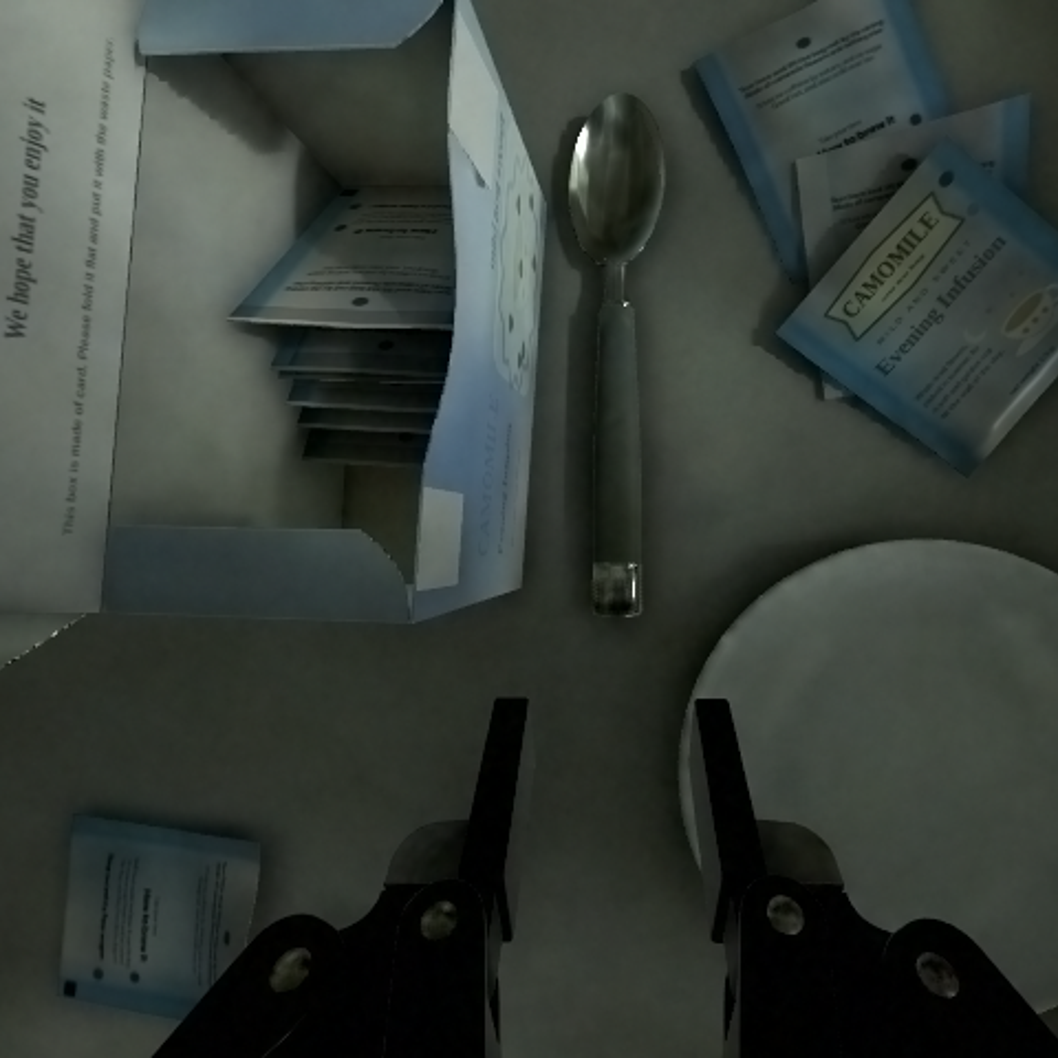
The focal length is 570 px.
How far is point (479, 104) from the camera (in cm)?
12.3
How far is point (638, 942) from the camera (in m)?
0.190
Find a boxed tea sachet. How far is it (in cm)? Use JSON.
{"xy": [371, 252], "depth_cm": 15.5}
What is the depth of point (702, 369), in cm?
18.8
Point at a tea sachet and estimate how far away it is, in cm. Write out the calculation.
Position in the image: (900, 300)
Edges: (861, 233), (1044, 390)
Apparent size = √((1044 - 861)² + (390 - 233)²) = 241 px
Physical size ≈ 7.2 cm
Distance = focal length · physical size / apparent size = 570 · 7.2 / 241 = 17.0 cm
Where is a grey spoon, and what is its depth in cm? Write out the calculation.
Position in the image: (620, 195)
Edges: (617, 92), (617, 616)
Apparent size = 616 - 92 = 524 px
Physical size ≈ 16.6 cm
Distance = focal length · physical size / apparent size = 570 · 16.6 / 524 = 18.1 cm
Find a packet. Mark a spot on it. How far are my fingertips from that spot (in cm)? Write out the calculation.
Where the fingertips would meet: pixel (611, 725), depth ≈ 12.6 cm
Packet: pixel (120, 933), depth ≈ 20.2 cm
Ahead = object depth - fingertip depth = 20.2 - 12.6 = 7.6 cm
Right of the fingertips ≈ -17.3 cm
Down from the fingertips ≈ 9.9 cm
Straight-line distance = √(ahead² + right² + down²) = √(7.6² + (-17.3)² + 9.9²) = 21.3 cm
